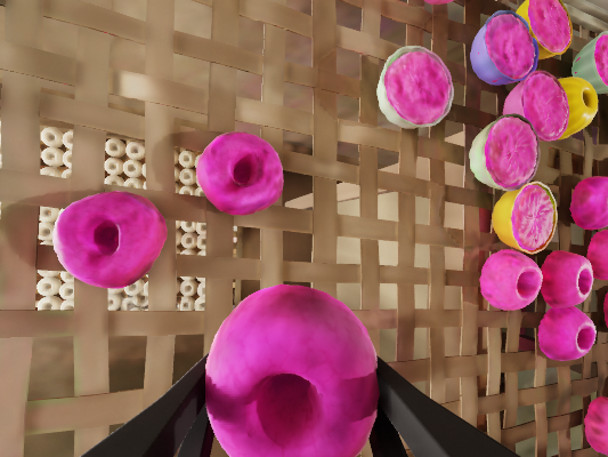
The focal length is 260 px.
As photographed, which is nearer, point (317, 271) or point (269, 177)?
point (269, 177)

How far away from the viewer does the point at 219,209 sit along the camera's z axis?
0.180 meters

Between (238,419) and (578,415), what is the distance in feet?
1.449

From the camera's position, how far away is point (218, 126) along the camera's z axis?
0.620 ft

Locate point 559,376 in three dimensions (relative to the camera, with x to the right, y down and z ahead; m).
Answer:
(0.278, 0.162, 0.308)

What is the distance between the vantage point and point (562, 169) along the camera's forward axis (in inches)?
12.21

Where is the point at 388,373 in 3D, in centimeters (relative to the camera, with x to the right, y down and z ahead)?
(2.5, 4.3, 8.0)

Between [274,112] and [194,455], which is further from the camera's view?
[274,112]

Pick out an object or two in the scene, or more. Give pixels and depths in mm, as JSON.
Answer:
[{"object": "yellow mould", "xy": [578, 111], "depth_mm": 276}, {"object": "pink filling", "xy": [507, 137], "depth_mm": 237}, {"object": "filled pale mint mould", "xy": [387, 106], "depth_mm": 210}, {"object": "pink ring", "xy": [95, 232], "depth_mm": 149}]

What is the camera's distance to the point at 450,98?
0.222m

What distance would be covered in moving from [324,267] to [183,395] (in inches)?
6.10

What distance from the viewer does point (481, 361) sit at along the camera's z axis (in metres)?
0.269

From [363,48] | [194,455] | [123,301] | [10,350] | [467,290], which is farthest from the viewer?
[123,301]

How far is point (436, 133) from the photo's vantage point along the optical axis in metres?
0.253

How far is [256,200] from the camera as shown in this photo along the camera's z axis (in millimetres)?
175

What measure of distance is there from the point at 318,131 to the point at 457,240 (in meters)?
0.167

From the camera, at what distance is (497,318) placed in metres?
0.275

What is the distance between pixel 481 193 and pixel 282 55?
0.225m
